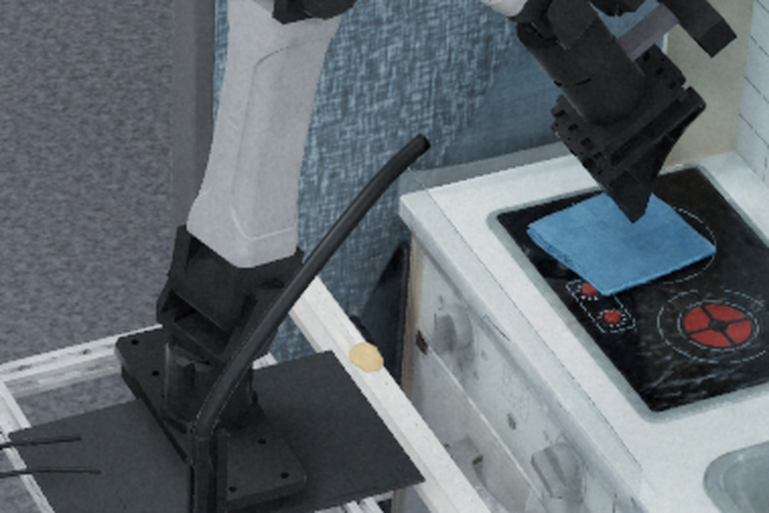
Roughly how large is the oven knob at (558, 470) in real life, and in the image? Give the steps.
Real span: about 4.2 cm
Opposite edges: (546, 446), (571, 496)
Span in pixels = sqrt((571 - 546)^2 + (496 - 446)^2) = 56 px
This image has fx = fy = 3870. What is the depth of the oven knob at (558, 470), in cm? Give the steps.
Distance = focal length * real span / span in pixels = 3870 * 4.2 / 56 = 290.2 cm
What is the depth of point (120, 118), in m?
4.216
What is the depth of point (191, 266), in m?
2.712
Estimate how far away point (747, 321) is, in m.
2.940
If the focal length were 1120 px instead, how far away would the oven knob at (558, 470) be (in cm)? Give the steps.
Distance = focal length * real span / span in pixels = 1120 * 4.2 / 56 = 84.0 cm
